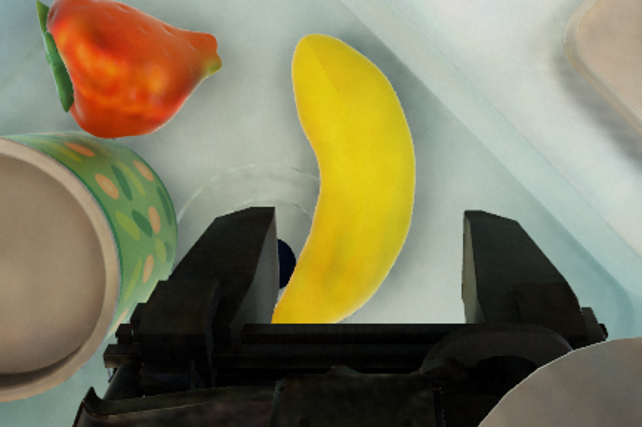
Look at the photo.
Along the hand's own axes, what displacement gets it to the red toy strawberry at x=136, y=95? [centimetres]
6 left, 4 up and 2 forward
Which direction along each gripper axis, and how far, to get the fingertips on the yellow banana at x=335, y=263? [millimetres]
10 left, 12 down and 13 forward
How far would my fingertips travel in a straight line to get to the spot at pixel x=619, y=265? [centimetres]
7
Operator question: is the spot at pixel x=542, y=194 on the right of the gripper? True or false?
True
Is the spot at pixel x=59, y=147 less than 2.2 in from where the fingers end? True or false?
False
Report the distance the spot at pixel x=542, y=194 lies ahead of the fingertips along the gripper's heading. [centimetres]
3
